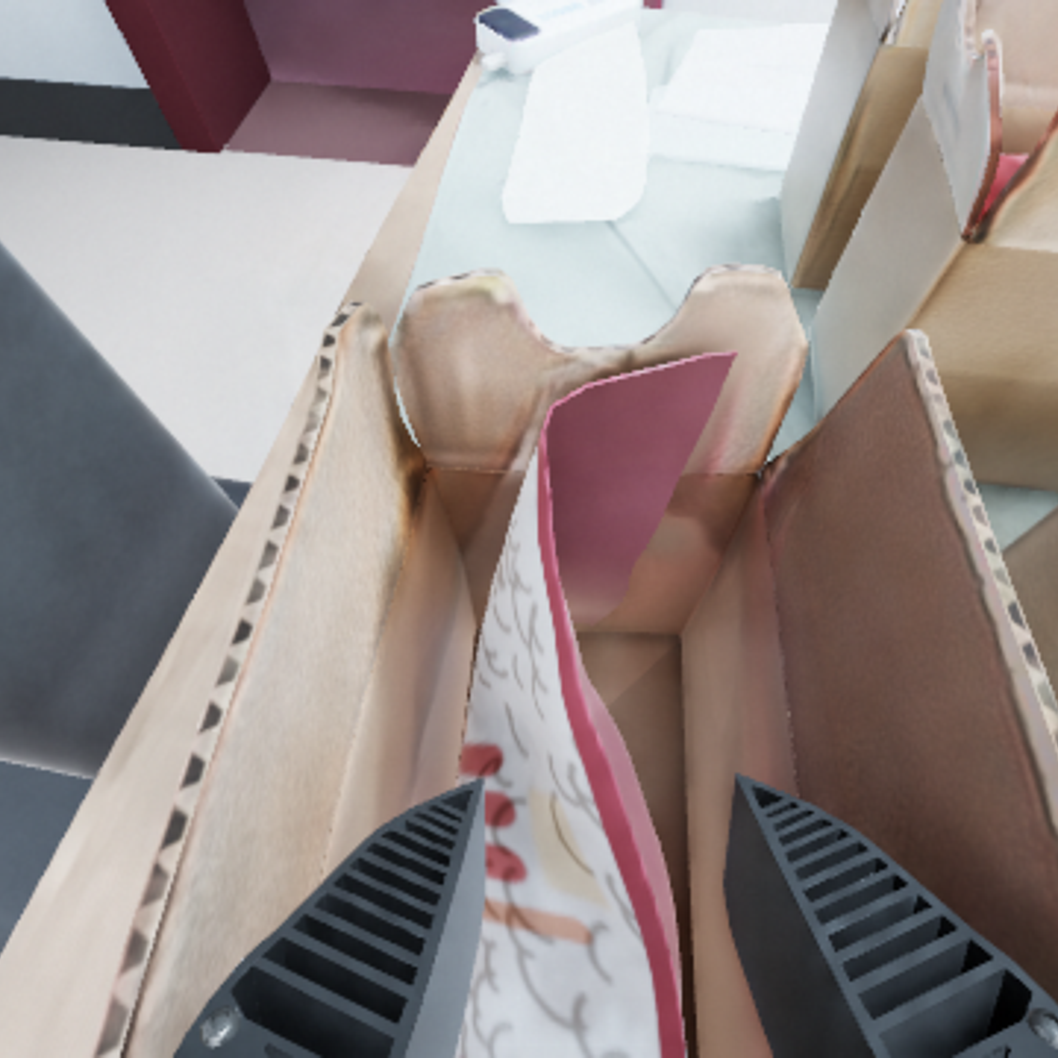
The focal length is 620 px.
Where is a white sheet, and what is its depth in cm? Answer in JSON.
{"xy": [595, 154], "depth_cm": 48.3}
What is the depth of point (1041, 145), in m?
0.191
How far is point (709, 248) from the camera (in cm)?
43.9
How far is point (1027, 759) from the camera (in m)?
0.091
